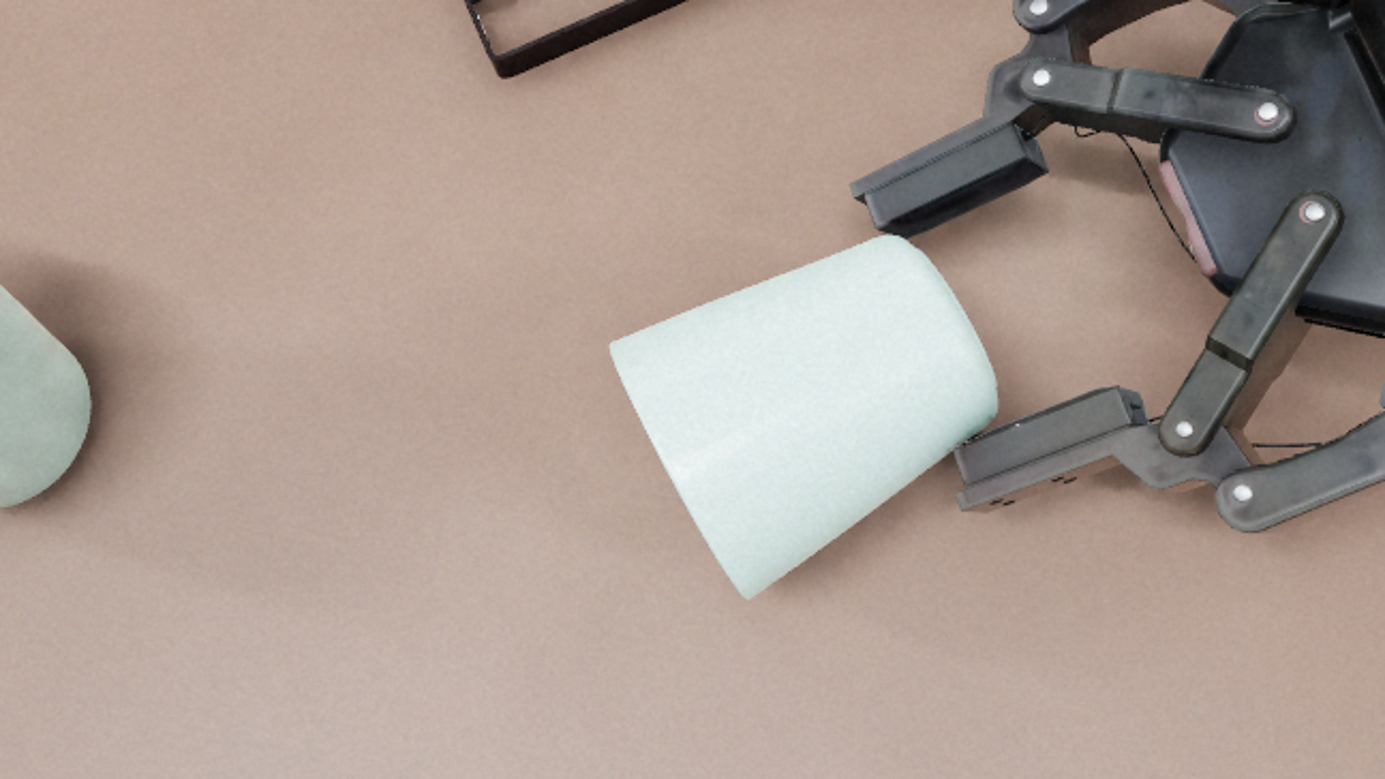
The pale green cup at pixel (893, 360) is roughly 8 centimetres across.
